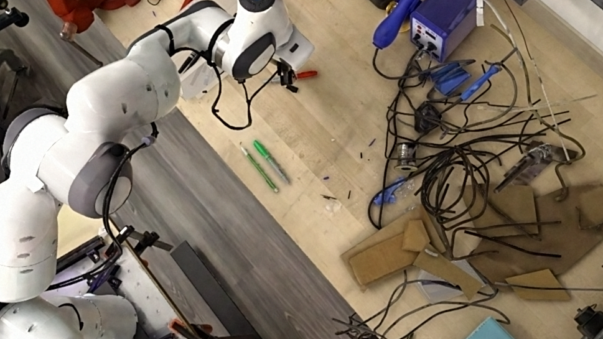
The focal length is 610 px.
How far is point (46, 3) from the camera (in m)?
2.759
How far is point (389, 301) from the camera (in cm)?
128.6
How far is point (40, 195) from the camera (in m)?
0.897
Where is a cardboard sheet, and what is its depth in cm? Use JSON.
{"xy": [386, 254], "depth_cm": 130.4}
